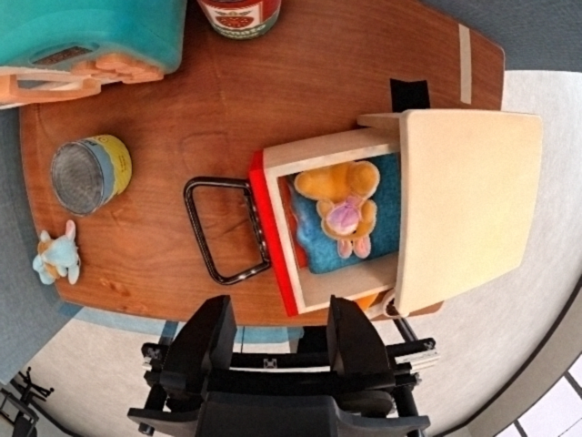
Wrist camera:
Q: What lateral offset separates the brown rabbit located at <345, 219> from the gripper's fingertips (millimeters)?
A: 38 to the right
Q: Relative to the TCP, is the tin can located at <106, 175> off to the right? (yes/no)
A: no
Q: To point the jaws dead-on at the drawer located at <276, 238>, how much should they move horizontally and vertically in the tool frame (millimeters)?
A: 4 to the left, then 10 up
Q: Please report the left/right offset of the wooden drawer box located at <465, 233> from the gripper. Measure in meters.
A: 0.131 to the right
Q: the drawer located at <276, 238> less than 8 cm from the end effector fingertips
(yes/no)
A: yes
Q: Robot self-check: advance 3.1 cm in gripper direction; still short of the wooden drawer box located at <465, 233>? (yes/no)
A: yes
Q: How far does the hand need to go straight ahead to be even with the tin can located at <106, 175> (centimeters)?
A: 7.7
